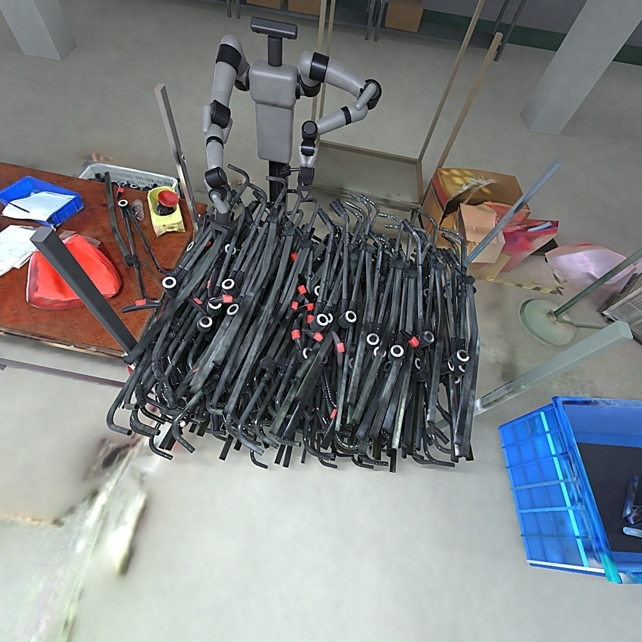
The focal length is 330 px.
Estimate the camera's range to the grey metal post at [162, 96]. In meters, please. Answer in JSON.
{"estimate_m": 1.05}

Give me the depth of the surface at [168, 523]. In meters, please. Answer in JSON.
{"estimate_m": 1.61}

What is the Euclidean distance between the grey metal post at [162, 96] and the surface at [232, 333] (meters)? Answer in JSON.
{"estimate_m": 0.79}

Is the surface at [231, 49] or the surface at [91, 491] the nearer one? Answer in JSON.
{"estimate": "surface at [231, 49]"}

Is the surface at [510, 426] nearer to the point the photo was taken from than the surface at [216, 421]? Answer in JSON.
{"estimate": false}

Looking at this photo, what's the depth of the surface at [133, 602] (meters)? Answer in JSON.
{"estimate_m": 1.45}

